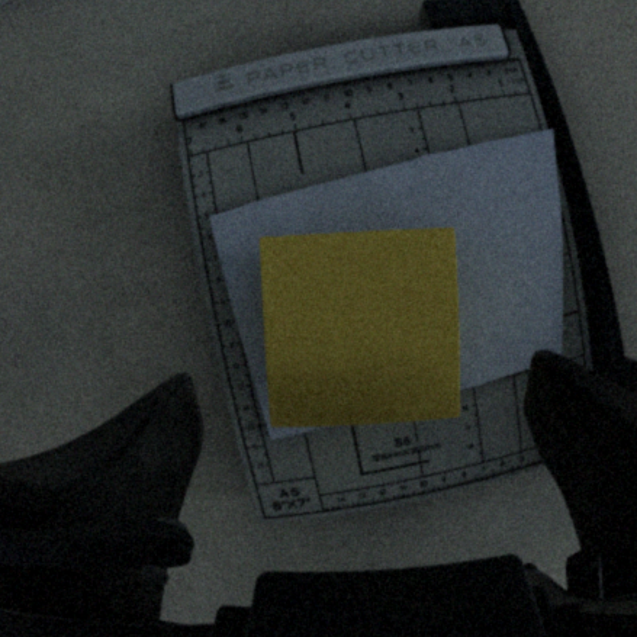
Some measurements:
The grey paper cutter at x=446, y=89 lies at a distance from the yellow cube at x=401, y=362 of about 0.133 meters.
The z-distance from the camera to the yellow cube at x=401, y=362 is 0.137 meters.
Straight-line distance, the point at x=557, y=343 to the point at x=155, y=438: 0.177 meters.
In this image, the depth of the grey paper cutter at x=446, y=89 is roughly 0.185 meters.
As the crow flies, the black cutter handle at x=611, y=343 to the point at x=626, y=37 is 0.201 meters.
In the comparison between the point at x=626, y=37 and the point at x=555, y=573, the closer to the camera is the point at x=626, y=37.
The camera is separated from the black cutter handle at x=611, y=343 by 0.185 meters.
